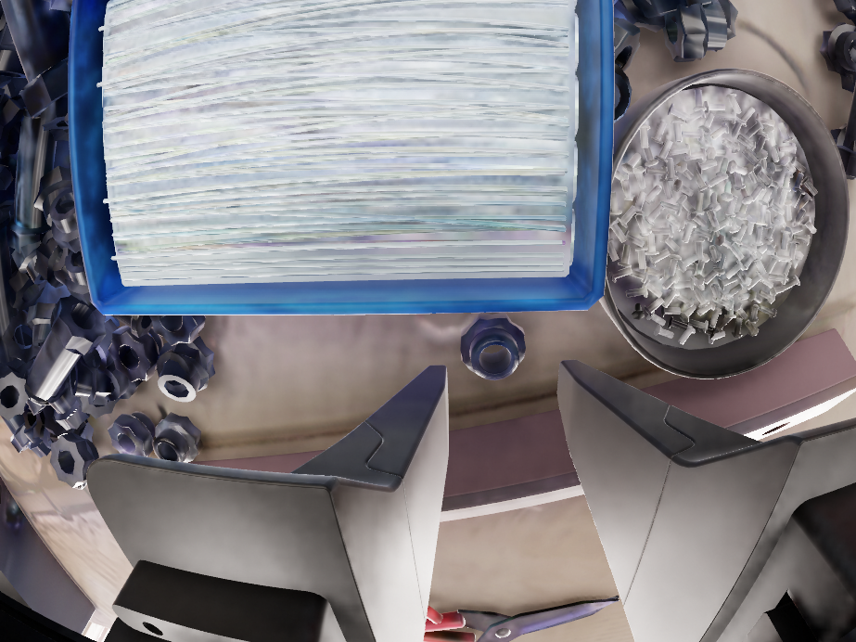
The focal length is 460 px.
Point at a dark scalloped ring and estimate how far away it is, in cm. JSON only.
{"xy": [495, 333], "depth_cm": 12.0}
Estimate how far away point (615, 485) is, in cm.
7.3
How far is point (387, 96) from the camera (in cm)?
7.5
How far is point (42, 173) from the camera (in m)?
0.092
